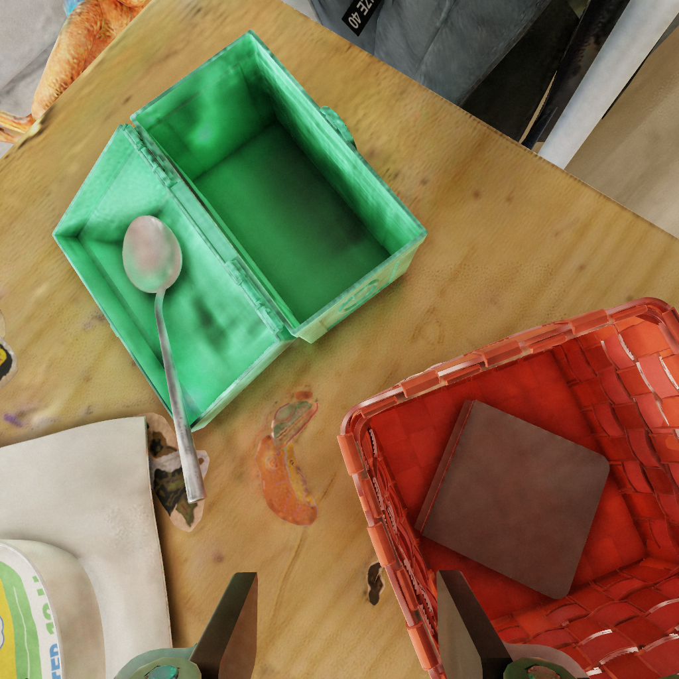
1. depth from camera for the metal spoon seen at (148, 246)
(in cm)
26.3cm
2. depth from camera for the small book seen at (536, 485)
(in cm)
21.5cm
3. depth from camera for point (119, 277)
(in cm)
25.3cm
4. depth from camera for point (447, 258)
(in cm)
25.9cm
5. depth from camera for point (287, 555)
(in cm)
23.1cm
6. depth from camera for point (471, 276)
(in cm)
25.7cm
